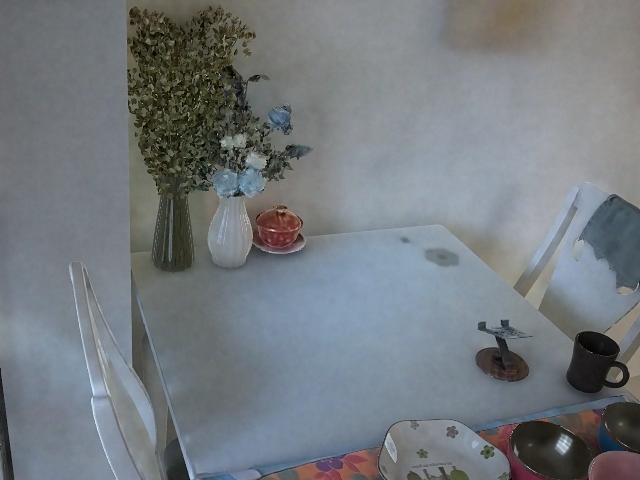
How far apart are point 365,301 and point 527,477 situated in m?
0.547

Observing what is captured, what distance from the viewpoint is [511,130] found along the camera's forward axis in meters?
1.884

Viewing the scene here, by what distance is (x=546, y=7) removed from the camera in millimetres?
1742

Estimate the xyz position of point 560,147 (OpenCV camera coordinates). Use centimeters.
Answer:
(65.1, -25.1, 197.6)

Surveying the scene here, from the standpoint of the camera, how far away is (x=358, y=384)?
50.21 inches

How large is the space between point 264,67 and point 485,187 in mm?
721

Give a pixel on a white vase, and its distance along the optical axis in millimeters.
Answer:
[238,232], 1530 millimeters

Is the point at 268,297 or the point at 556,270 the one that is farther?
the point at 556,270

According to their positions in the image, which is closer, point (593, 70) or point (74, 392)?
point (74, 392)

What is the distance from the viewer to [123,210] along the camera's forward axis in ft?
4.389

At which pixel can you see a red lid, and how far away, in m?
[282,216], 1.625 m

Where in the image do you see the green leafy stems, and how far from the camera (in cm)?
(170, 164), 143.4 cm

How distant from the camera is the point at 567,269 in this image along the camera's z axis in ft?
5.935

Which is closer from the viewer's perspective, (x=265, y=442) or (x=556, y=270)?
(x=265, y=442)

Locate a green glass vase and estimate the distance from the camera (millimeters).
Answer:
[177, 252], 1512 millimeters

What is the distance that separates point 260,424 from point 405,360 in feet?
1.061

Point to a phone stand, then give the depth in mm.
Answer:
(507, 362), 1347 mm

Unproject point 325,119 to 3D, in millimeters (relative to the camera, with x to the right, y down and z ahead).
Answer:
(13, -275, 1665)

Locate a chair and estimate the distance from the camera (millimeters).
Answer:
(134, 410), 1293 millimeters

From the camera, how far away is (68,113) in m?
1.216

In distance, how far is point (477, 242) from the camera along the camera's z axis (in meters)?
2.032

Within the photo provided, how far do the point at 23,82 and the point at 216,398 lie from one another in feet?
1.960

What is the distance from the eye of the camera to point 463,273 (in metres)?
1.660
